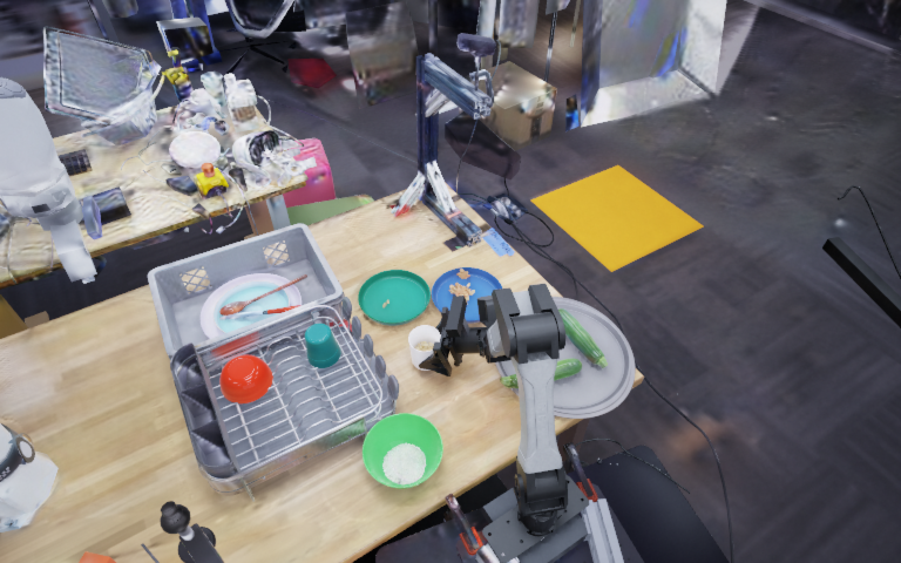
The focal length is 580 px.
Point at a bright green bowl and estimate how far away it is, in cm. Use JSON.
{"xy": [431, 438], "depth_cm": 118.4}
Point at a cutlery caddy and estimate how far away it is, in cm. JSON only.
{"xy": [194, 397], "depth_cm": 115.0}
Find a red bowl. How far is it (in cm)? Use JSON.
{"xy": [246, 387], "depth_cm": 121.1}
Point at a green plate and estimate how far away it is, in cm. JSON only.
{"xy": [384, 289], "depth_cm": 152.3}
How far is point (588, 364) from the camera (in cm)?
136.2
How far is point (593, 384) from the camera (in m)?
1.32
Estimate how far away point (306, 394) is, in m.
1.27
